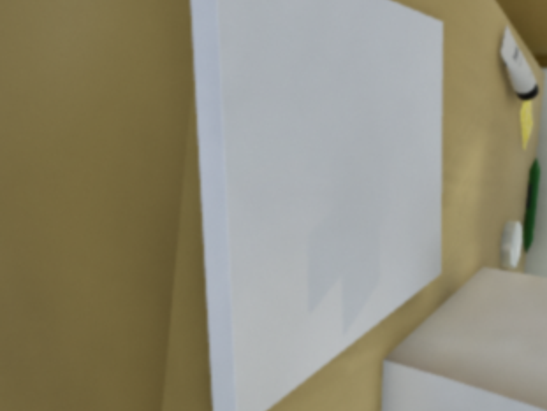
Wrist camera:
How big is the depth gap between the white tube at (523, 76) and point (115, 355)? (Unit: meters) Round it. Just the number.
0.28
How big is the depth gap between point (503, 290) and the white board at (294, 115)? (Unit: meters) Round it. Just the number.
0.29
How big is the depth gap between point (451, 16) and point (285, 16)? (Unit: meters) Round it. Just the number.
0.21
